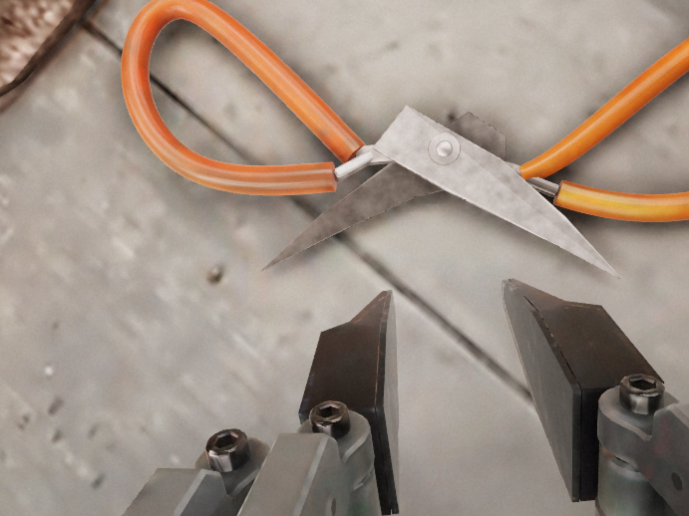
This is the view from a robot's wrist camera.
how far do I still have to push forward to be even with the orange handled scissors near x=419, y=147
(in meters) Answer in a sentence.
=> Projected onto the approach axis, the distance from the fingertips to the orange handled scissors comes to 0.065 meters.
Can you tell me how I should move the hand, sideways, vertically and forward or back, to get to point x=341, y=176, in meters? Answer in a sentence.
=> In gripper coordinates, the offset from the fingertips to point x=341, y=176 is 0.032 meters to the left, 0.017 meters up and 0.060 meters forward.
What's the along-axis gap between the gripper tips and point x=450, y=175, in meters? Answer in a sentence.
=> Looking down the gripper's axis, the fingertips are behind point x=450, y=175 by 0.061 meters.
Please tell me if, in the camera image, the end effector must shift up or down to be aimed at the orange handled scissors. Answer in a sentence.
=> Judging by the wrist camera, the tool tip reaches alignment with the orange handled scissors by moving up.
